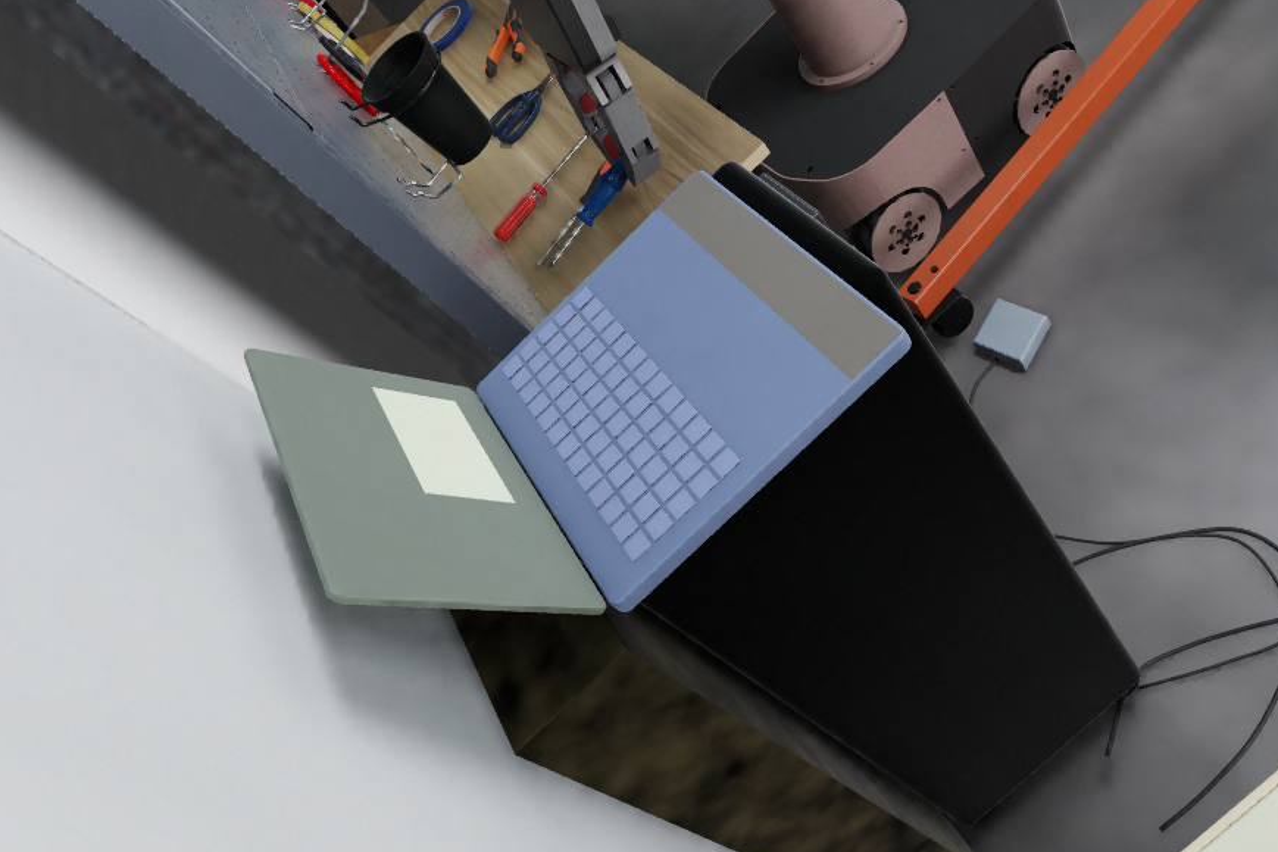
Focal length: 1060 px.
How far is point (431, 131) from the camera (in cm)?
111.0
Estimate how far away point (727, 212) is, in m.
0.77
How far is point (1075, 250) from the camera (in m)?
1.65
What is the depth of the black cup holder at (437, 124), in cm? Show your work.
True size: about 9.0 cm
Edge pixels: (422, 94), (483, 149)
Size in the image = sqrt((483 - 422)^2 + (149 - 94)^2) = 82 px
Depth = focal length * true size / size in the image = 1060 * 9.0 / 82 = 116.3 cm
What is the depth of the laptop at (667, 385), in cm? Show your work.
True size: about 24.5 cm
Edge pixels: (544, 501), (808, 254)
Size in the image = sqrt((808 - 544)^2 + (501 - 254)^2) = 362 px
Depth = focal length * true size / size in the image = 1060 * 24.5 / 362 = 71.7 cm
